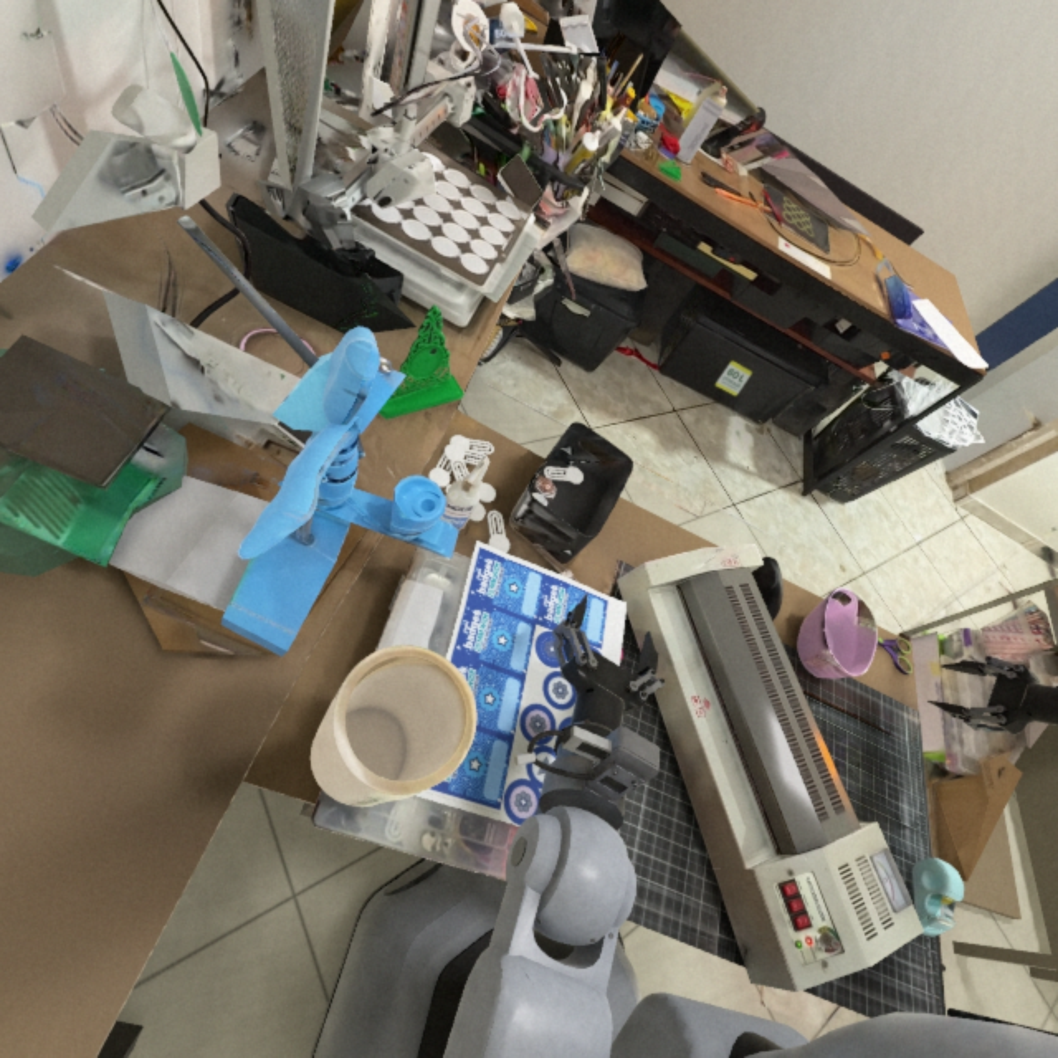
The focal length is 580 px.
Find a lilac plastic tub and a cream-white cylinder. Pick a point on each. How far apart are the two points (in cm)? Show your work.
Lilac plastic tub: pixel (837, 637), depth ~ 97.1 cm
Cream-white cylinder: pixel (405, 716), depth ~ 57.0 cm
Difference across the image ~ 63.6 cm
Depth difference = 97.1 - 57.0 = 40.1 cm
Total distance = sqrt(difference across the image**2 + depth difference**2) = sqrt(63.6**2 + 40.1**2) = 75.2 cm
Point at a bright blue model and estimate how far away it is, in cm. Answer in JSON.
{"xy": [233, 539], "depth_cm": 58.0}
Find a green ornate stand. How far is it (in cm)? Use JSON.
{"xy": [425, 384], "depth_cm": 82.7}
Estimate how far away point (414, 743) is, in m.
0.563
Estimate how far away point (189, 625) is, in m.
0.599
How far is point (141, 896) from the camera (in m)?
0.501
